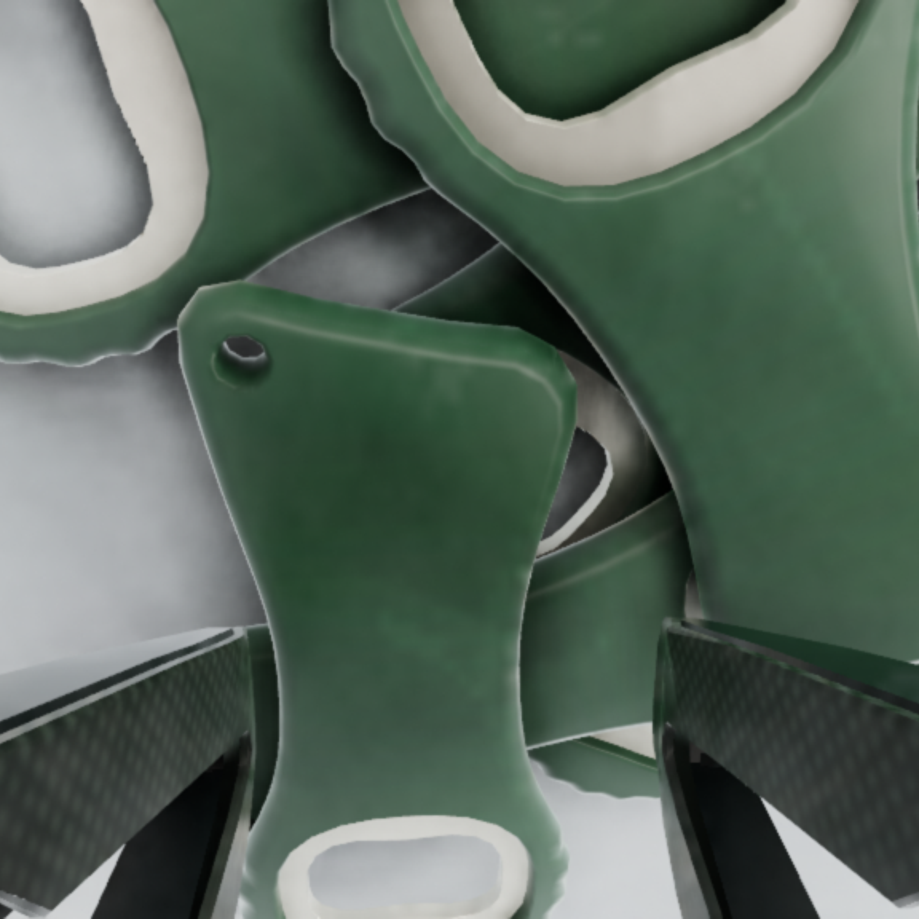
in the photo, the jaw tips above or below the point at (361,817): above
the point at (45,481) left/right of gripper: left
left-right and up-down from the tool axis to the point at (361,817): 1.2 cm to the left, 2.5 cm down
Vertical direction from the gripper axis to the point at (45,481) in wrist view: up
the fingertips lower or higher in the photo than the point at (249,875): higher
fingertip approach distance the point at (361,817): 1.5 cm
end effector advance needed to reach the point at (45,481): 2.0 cm
